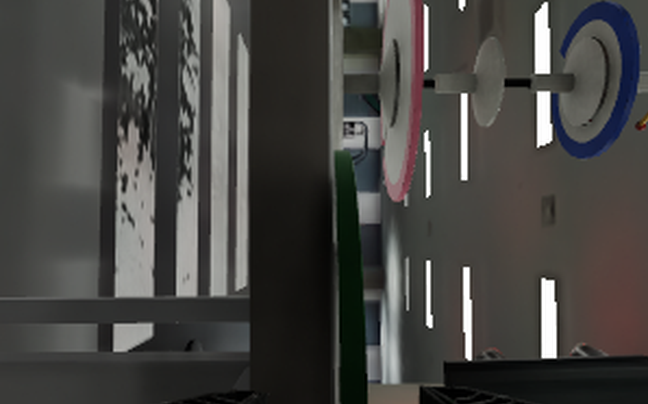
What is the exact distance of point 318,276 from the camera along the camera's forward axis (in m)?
0.143

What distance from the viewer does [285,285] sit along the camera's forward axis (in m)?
0.143

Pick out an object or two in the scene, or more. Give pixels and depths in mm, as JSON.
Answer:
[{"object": "round plate", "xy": [622, 77], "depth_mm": 409}, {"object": "stand", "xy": [575, 92], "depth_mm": 460}, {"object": "big platter", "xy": [409, 137], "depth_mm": 379}]

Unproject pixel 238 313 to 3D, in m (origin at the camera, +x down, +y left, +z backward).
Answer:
(0.136, 0.105, -0.588)

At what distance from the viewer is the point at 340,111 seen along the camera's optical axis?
39.9 cm

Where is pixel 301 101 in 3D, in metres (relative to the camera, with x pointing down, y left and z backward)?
(-0.030, 0.007, -0.148)

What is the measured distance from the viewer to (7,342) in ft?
3.777

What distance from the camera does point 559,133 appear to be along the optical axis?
0.516 metres

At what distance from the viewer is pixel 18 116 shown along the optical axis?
3.980ft

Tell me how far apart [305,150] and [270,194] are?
0.65 inches

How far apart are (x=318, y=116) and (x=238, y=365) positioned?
0.167m

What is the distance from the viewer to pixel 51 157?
4.440 ft

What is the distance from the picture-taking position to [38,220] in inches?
50.61
